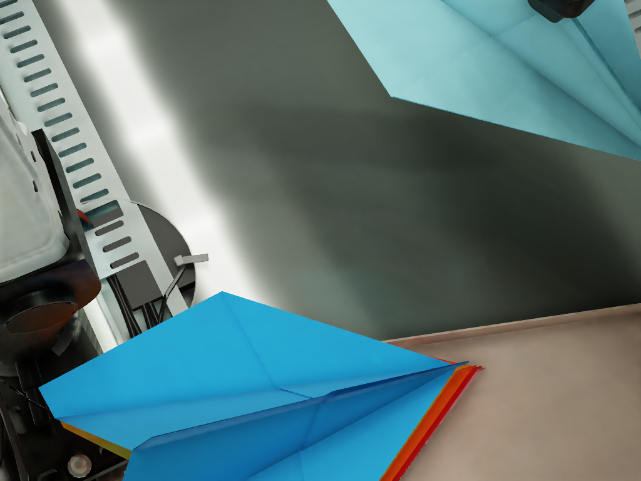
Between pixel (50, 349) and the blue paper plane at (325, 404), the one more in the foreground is the blue paper plane at (325, 404).
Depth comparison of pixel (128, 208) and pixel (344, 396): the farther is pixel (128, 208).
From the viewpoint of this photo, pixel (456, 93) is 47.2 centimeters away.
